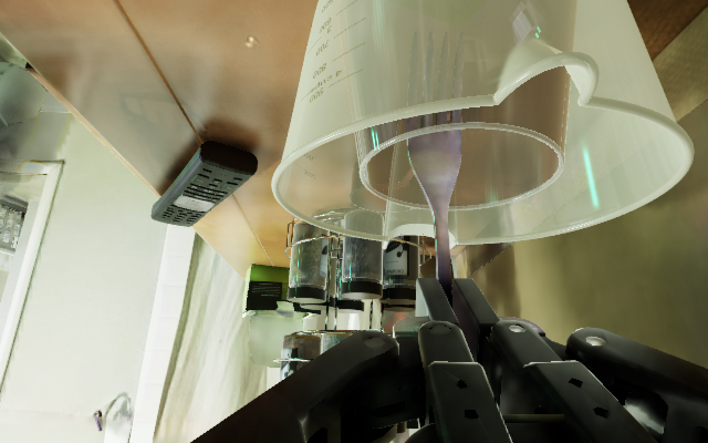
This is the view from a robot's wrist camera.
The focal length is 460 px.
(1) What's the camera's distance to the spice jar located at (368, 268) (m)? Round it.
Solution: 0.47 metres.
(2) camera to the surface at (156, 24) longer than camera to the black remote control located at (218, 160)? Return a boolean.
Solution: false
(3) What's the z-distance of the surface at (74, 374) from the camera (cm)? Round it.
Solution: Close to 158 centimetres.
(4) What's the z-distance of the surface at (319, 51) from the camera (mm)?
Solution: Its depth is about 148 millimetres.
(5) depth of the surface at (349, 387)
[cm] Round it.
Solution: Around 10 centimetres.
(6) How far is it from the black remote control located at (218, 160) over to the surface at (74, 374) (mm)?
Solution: roughly 1574 millimetres
